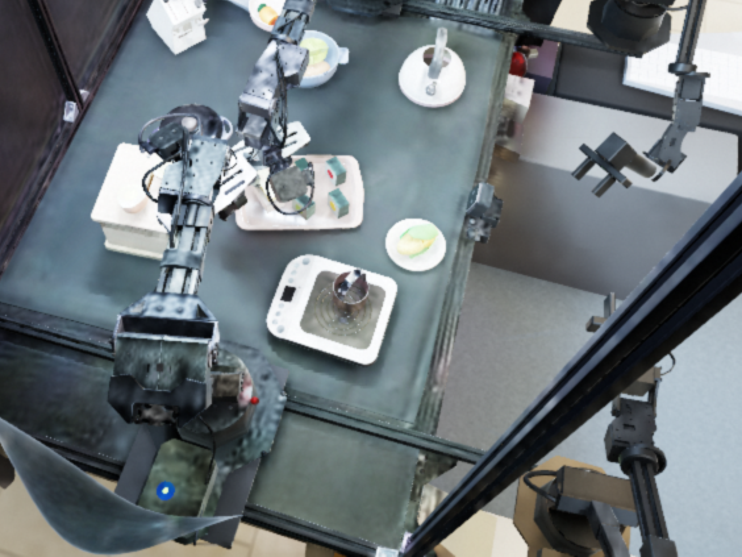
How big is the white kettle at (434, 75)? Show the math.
Actual span ≈ 11.6 cm
Edge pixels: (409, 100), (456, 55)
Span in the image = √((456 − 409)² + (100 − 55)²) = 65 px
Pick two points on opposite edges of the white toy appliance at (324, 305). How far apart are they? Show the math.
Actual span ≈ 18.4 cm
Edge pixels: (276, 290), (386, 326)
Span in the image = √((386 − 276)² + (326 − 290)²) = 116 px
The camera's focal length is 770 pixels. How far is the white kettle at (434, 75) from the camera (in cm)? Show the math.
Depth = focal length × actual span ÷ span in the image = 770 × 11.6 ÷ 65 = 137.4 cm
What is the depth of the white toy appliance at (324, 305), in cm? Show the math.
Depth = focal length × actual span ÷ span in the image = 770 × 18.4 ÷ 116 = 122.1 cm
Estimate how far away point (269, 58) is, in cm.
113.1
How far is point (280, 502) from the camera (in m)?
1.111
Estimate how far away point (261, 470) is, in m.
1.133
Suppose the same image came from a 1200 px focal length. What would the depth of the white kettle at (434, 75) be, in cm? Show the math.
Depth = focal length × actual span ÷ span in the image = 1200 × 11.6 ÷ 65 = 214.2 cm
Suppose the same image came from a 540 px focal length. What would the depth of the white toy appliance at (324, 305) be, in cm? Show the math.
Depth = focal length × actual span ÷ span in the image = 540 × 18.4 ÷ 116 = 85.7 cm
